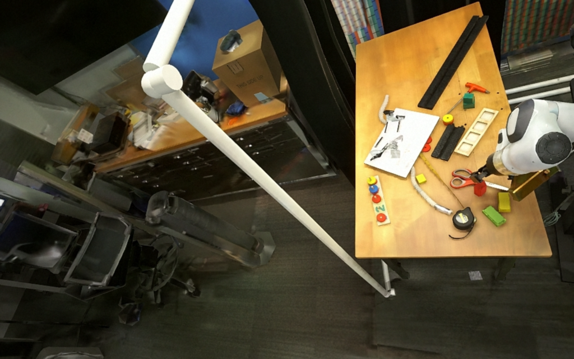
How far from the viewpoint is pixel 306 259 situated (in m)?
2.199

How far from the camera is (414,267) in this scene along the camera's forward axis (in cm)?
182.0

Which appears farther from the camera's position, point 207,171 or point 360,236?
point 207,171

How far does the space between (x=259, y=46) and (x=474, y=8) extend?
3.368 ft

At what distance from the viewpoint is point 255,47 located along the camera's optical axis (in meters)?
1.472

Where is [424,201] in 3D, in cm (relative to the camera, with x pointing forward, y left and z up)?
(111.9, -51.6, -8.3)

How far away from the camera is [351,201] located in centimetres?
223.1

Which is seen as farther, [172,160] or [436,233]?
[172,160]

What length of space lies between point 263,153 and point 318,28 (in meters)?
0.896

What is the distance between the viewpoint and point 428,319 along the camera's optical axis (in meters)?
1.670

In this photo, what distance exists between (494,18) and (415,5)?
0.445m

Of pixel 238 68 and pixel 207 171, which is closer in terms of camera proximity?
pixel 238 68

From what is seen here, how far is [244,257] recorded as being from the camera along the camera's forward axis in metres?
2.175

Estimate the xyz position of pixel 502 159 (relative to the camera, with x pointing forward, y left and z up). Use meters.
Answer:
(0.786, -0.570, 0.054)

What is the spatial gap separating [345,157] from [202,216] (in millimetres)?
957

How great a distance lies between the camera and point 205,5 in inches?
74.78

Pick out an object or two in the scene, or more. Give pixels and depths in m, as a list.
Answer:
- orange handled scissors (466, 180): 1.068 m
- long black track (473, 26): 1.346 m
- white board (390, 145): 1.254 m
- small wooden tray (471, 136): 1.137 m
- tape measure (463, 223): 0.994 m
- green block (491, 213): 0.973 m

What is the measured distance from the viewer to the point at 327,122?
1.568m
